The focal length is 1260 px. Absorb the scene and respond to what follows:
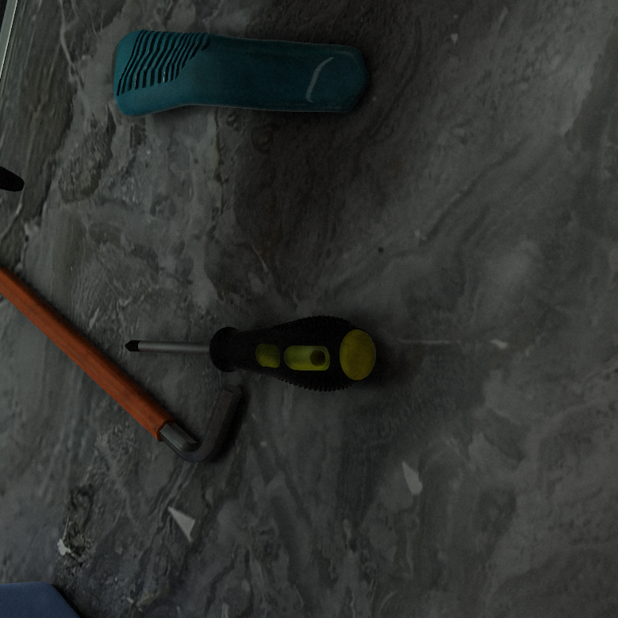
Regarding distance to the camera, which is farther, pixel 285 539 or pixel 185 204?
pixel 185 204

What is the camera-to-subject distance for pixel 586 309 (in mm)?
407

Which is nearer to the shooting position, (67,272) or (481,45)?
(481,45)

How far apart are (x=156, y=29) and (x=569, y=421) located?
27.6cm

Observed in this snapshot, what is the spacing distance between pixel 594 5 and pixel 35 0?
0.338m

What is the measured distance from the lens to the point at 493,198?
0.434 meters

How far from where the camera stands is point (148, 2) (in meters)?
0.576

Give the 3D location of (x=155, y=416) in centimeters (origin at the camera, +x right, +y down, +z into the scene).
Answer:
(-6.7, 4.7, 54.8)

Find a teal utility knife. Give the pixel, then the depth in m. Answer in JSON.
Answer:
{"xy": [266, 66], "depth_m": 0.500}

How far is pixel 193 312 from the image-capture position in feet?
1.791

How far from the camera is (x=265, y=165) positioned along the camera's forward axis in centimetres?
51.6

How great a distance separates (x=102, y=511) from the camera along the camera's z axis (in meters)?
0.588

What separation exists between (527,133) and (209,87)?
6.04 inches

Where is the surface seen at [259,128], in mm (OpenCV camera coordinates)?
(-21, -75, 520)

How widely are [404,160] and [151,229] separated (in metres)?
0.151

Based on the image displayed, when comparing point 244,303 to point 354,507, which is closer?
point 354,507

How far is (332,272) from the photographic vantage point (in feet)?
1.600

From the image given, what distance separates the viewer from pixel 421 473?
1.487 feet
